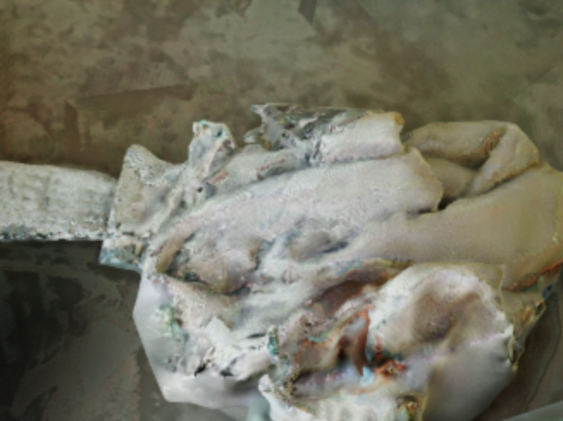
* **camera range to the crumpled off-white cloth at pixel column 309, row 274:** 80.0 centimeters
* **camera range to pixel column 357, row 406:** 78.4 centimeters
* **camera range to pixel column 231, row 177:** 81.9 centimeters
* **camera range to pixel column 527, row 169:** 86.1 centimeters
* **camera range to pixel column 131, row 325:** 85.9 centimeters
